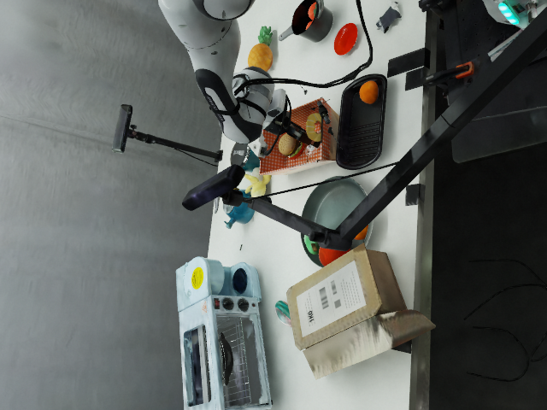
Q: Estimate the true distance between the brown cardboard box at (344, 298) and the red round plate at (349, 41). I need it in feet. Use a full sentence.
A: The segment joining the brown cardboard box at (344, 298) and the red round plate at (349, 41) has a length of 2.5 ft.
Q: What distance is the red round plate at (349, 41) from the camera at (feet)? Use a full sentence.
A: As far as I can tell, the red round plate at (349, 41) is 4.2 ft from the camera.
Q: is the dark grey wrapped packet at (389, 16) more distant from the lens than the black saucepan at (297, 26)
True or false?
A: false
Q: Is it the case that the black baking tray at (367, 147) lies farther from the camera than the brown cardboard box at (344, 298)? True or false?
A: true
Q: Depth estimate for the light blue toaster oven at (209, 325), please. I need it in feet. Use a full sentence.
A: The distance from the camera to the light blue toaster oven at (209, 325) is 4.0 ft.
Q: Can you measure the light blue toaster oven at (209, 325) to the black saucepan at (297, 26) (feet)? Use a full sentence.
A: The estimated distance from the black saucepan at (297, 26) to the light blue toaster oven at (209, 325) is 3.1 ft.
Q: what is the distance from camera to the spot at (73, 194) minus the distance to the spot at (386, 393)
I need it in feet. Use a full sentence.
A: With the spot at (386, 393) set to zero depth, the spot at (73, 194) sits at 2.8 ft.
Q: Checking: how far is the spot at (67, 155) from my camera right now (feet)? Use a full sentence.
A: The range from the camera to the spot at (67, 155) is 6.0 ft.
